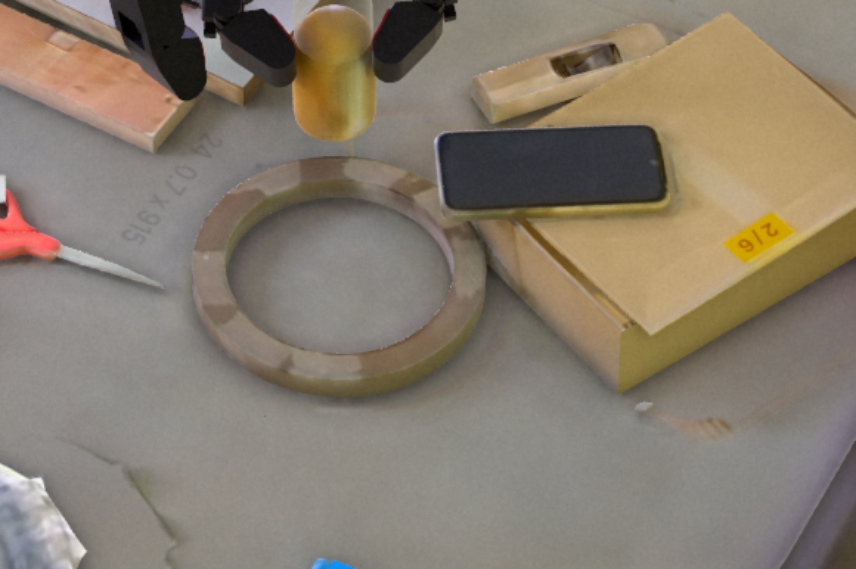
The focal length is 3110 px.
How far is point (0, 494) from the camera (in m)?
2.13
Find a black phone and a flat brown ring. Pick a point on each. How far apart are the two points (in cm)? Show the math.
Black phone: at (602, 170), depth ≈ 223.0 cm
Flat brown ring: at (384, 179), depth ≈ 229.9 cm
Gap in the image plane ≈ 15.5 cm
Depth gap = 229.9 - 223.0 = 6.9 cm
Total distance = √(gap in the image plane² + depth gap²) = √(15.5² + 6.9²) = 17.0 cm
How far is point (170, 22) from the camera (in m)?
1.98
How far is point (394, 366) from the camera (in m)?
2.19
